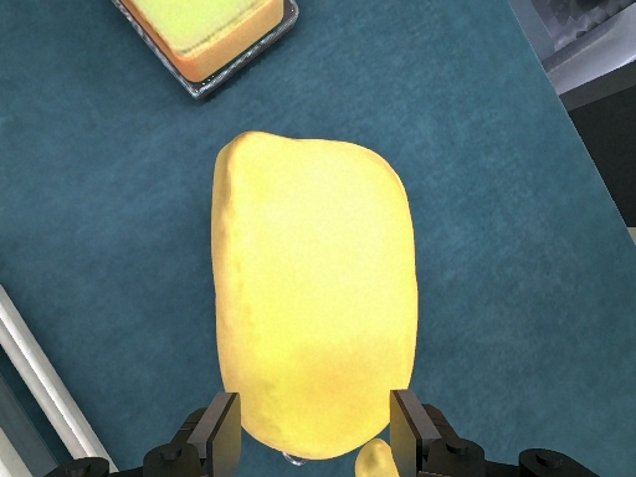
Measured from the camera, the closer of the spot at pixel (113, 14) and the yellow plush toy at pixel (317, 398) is the yellow plush toy at pixel (317, 398).
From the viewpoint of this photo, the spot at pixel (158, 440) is 10.8 inches away.
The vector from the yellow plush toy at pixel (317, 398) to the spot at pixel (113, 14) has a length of 9.8 inches.
